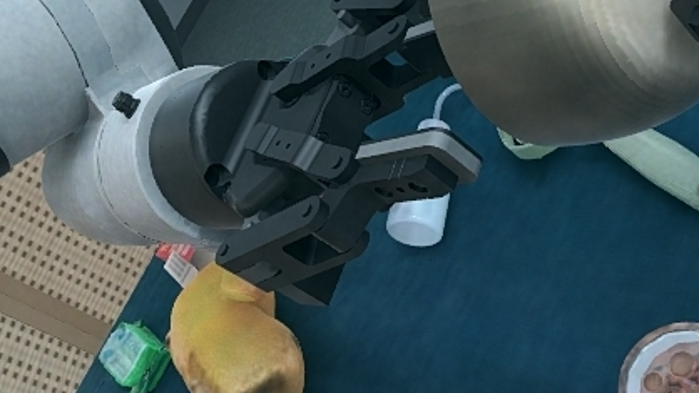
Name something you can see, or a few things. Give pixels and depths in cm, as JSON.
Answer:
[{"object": "green tissue packet", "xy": [129, 368], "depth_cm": 87.9}, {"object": "lint roller", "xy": [653, 156], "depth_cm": 52.2}, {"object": "yellow plush toy", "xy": [261, 377], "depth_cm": 63.5}]

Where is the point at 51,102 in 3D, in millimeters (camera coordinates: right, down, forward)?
(-152, -48, 386)

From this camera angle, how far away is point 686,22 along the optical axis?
20.6 cm

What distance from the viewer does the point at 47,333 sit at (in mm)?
1379

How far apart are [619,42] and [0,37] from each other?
0.29 metres

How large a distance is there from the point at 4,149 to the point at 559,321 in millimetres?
371

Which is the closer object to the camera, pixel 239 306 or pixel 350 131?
pixel 350 131

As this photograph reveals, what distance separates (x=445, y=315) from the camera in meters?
0.62

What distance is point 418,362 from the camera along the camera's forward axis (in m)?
0.61

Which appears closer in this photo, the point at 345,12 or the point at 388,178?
the point at 388,178

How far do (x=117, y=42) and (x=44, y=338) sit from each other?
3.657ft

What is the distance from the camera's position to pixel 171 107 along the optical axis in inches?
13.49

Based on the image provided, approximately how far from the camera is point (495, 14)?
214 millimetres

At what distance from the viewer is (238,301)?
2.333 ft

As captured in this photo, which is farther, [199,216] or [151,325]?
[151,325]

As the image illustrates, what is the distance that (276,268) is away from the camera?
285mm

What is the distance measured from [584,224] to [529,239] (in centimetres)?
4.6

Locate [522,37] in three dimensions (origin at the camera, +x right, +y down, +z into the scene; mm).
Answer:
(47, -43, 213)
